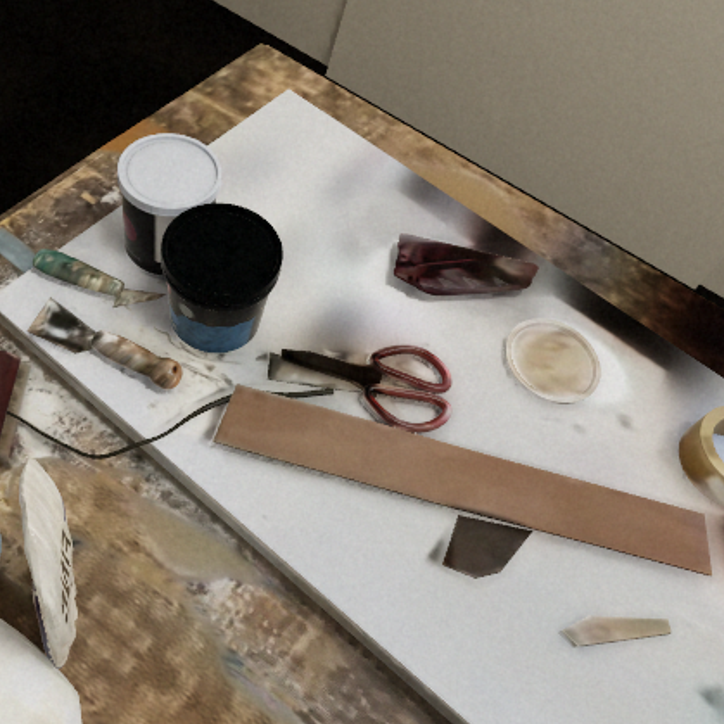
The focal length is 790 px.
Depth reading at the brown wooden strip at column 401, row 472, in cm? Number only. 83.6
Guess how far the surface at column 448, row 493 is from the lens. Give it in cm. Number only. 83.6
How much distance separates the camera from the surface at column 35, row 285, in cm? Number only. 86.4
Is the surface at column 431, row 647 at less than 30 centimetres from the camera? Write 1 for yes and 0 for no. 0
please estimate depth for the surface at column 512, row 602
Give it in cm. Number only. 80.2
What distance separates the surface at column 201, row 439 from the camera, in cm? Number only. 81.5
